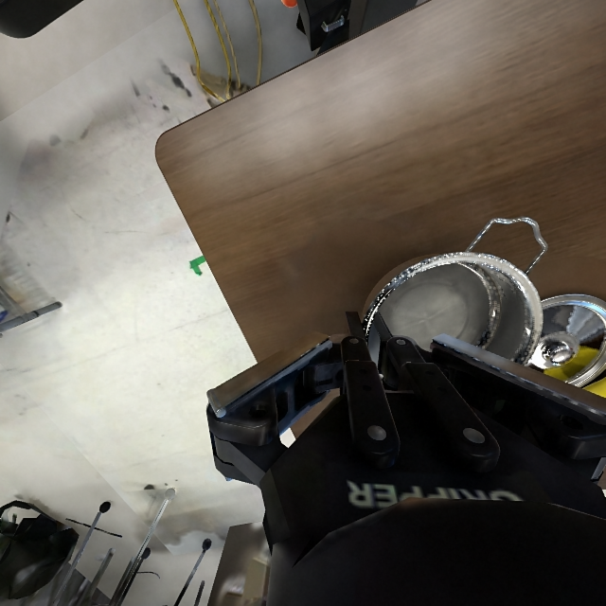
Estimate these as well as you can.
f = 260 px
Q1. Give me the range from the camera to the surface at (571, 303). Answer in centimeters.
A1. 20.5

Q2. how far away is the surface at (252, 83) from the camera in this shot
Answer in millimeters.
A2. 759

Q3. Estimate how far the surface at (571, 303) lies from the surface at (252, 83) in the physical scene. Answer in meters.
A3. 0.911

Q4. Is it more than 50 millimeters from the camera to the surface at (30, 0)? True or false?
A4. true

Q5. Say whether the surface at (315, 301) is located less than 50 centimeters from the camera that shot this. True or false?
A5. true

